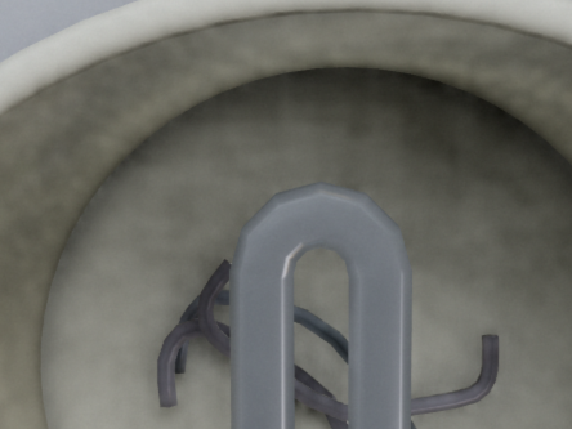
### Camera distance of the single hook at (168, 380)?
From the viewpoint of this photo, the single hook at (168, 380) is 0.135 m away.

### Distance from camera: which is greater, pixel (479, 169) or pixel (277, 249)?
Seen from the camera, of pixel (479, 169) and pixel (277, 249) the further one is pixel (479, 169).

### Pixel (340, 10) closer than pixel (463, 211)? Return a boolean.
True

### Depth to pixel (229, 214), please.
Pixel (229, 214) has a depth from the camera of 0.136 m.

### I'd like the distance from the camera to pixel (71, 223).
From where the picture was taken, pixel (71, 223) is about 0.135 m away.

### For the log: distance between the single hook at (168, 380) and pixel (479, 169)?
The actual distance between the single hook at (168, 380) and pixel (479, 169) is close to 0.048 m.

